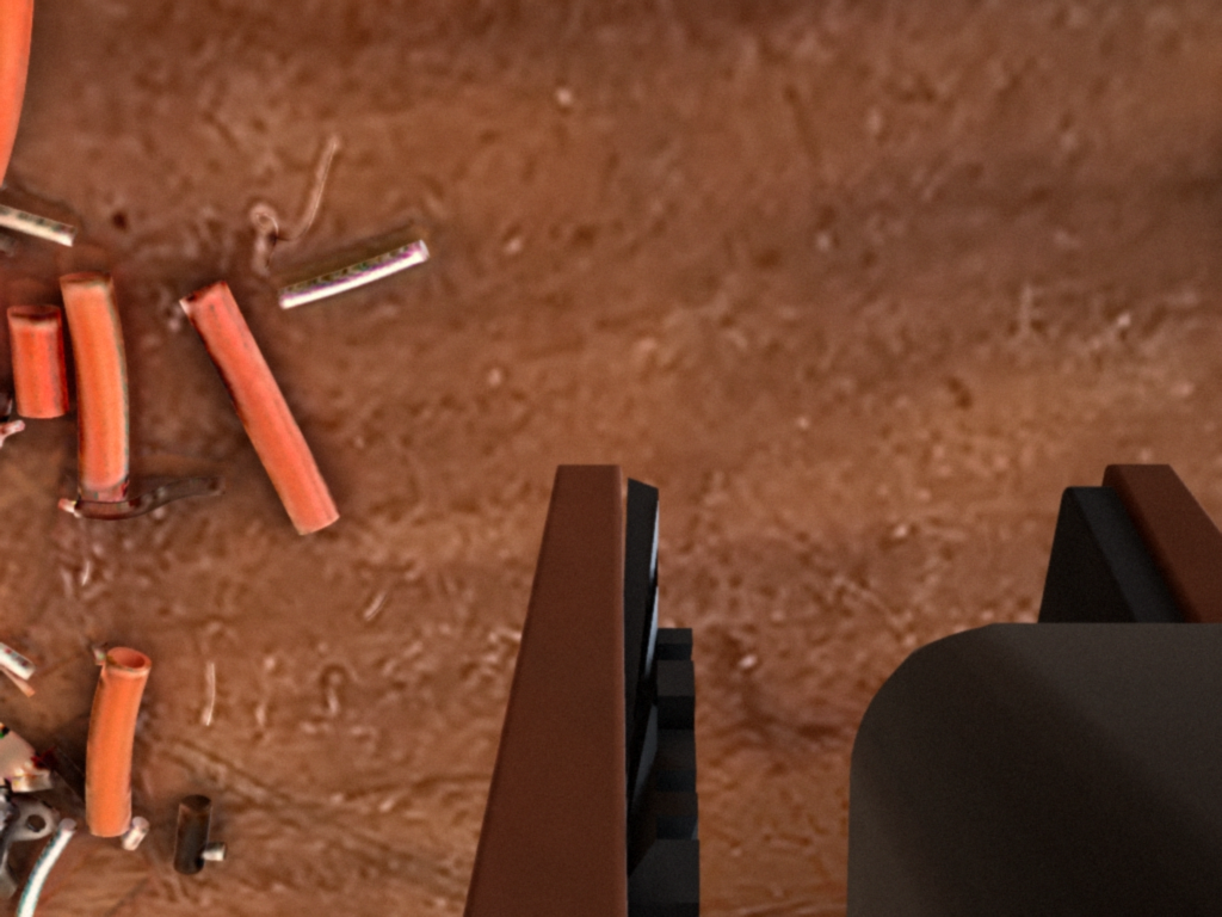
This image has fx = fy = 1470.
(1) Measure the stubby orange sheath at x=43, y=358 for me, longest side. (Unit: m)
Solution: 0.019
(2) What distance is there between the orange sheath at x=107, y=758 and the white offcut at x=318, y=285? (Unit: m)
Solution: 0.096
